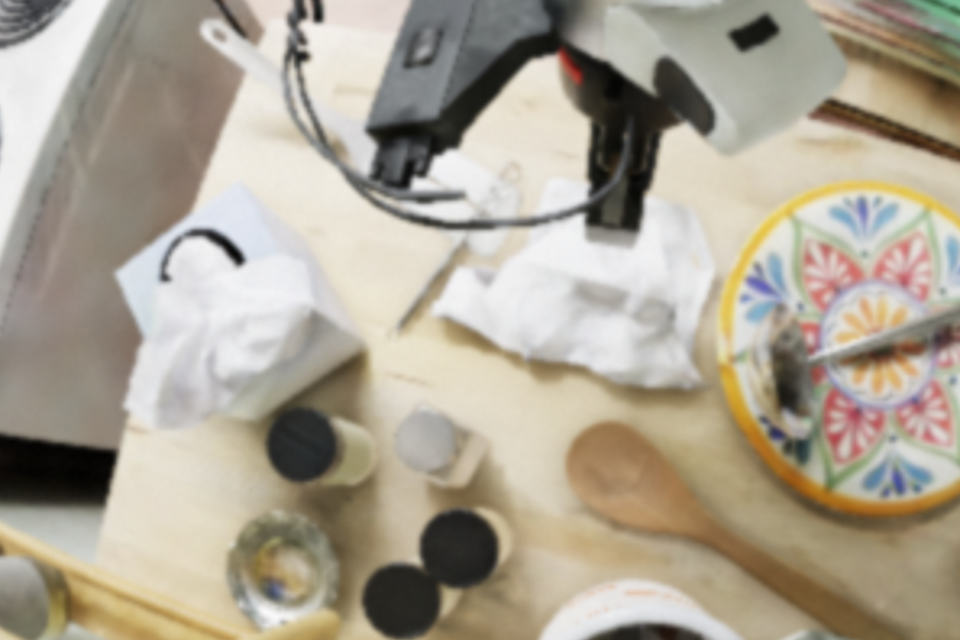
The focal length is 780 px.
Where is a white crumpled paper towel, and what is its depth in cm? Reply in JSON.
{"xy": [564, 311], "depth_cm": 57.5}
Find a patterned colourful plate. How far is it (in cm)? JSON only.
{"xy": [906, 247], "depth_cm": 59.1}
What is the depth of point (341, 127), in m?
0.62
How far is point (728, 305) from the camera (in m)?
0.58
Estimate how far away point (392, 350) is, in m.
0.60
